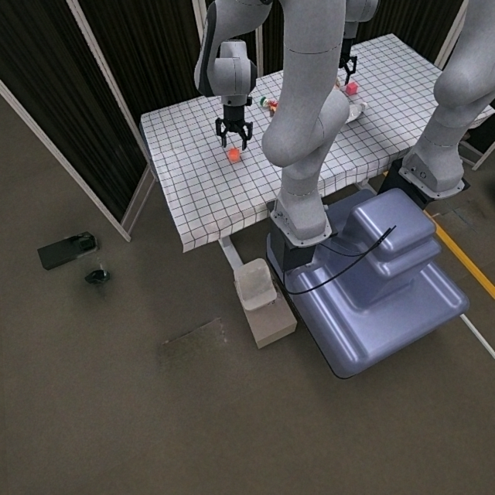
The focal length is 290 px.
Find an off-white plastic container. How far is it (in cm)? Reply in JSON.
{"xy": [251, 295], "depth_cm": 129.4}
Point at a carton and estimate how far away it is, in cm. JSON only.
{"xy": [266, 326], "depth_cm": 136.1}
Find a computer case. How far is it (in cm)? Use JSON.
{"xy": [67, 247], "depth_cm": 183.7}
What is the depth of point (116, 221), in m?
1.712
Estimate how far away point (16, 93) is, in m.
1.046
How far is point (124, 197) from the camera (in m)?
1.762
